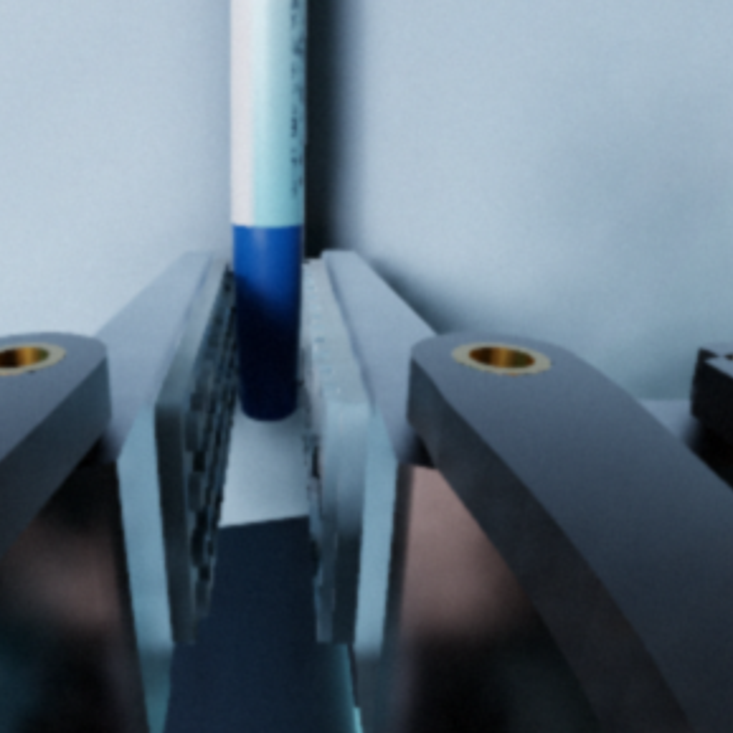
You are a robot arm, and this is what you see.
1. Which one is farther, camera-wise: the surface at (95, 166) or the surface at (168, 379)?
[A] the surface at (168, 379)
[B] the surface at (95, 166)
B
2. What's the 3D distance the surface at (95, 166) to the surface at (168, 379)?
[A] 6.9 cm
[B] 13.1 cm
A
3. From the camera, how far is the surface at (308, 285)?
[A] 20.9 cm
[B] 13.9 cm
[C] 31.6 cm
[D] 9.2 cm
D
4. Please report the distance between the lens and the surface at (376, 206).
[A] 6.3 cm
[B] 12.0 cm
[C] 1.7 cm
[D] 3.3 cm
B
